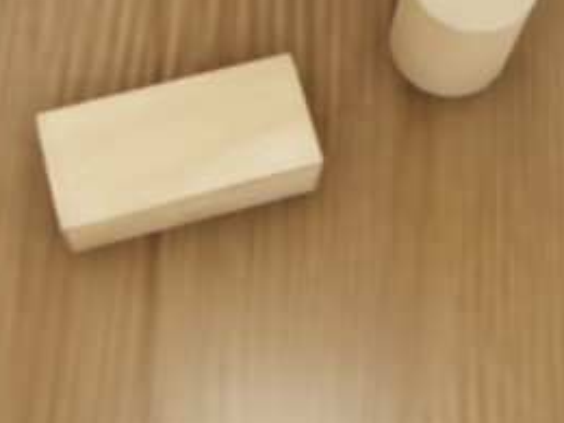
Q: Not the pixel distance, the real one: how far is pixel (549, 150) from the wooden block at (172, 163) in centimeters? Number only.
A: 9.1
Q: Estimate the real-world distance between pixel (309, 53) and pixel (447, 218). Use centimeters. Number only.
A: 5.4
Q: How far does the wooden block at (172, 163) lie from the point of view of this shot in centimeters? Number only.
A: 23.4
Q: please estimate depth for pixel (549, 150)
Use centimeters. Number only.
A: 25.6
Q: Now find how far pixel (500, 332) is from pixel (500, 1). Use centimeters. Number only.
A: 7.3
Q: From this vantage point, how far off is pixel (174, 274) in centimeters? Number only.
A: 24.0
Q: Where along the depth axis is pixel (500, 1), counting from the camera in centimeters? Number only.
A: 23.4
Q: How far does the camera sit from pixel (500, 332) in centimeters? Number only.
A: 23.9
